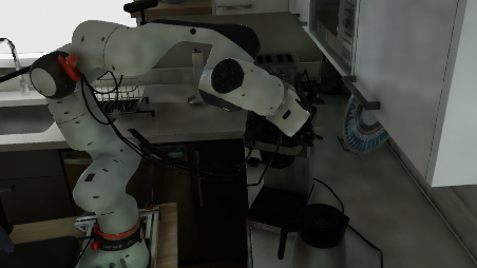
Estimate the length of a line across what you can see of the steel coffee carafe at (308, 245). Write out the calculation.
Physical size ≈ 17.8 cm
Opposite edges: (278, 244), (346, 248)
Size in the image = sqrt((346 - 278)^2 + (248 - 244)^2) = 68 px
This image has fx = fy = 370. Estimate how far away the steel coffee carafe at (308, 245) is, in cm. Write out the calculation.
Distance from the camera = focal length * physical size / size in the image = 370 * 17.8 / 68 = 96.9 cm
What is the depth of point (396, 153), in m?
1.583
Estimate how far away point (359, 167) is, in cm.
150.8
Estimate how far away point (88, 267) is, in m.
1.086
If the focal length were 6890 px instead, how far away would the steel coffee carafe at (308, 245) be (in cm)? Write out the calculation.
Distance from the camera = focal length * physical size / size in the image = 6890 * 17.8 / 68 = 1803.6 cm
